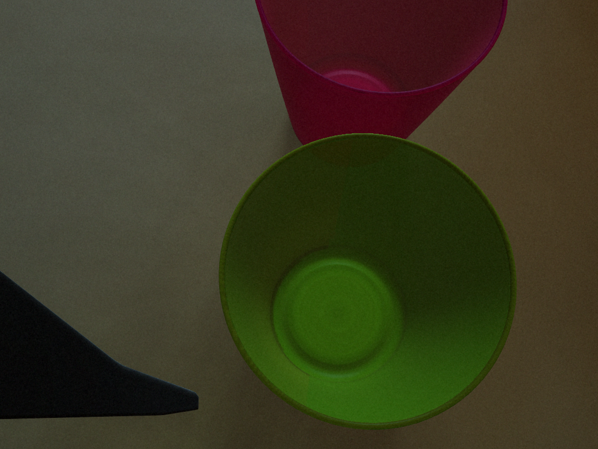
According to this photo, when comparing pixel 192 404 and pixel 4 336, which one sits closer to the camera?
pixel 4 336

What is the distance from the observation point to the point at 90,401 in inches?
3.24

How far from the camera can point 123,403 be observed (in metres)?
0.091

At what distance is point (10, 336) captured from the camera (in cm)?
6.8

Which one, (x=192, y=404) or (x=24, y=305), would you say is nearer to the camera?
(x=24, y=305)

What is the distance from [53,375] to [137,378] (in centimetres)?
2.2

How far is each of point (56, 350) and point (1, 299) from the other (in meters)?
0.012

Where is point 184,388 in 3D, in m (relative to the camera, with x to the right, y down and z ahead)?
(-0.023, 0.033, 0.115)

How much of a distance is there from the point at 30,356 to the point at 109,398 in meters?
0.020

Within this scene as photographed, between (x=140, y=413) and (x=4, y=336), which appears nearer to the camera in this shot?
(x=4, y=336)

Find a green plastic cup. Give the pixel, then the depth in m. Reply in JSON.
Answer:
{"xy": [403, 322], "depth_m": 0.228}

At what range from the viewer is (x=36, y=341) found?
0.237 feet

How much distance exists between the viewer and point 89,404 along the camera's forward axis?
82mm

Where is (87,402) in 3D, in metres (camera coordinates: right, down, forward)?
(-0.030, 0.025, 0.082)

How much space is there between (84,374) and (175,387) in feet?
0.103

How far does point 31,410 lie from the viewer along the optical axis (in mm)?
70

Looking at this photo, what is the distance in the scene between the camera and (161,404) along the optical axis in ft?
0.340

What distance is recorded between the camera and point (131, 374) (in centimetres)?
9.4
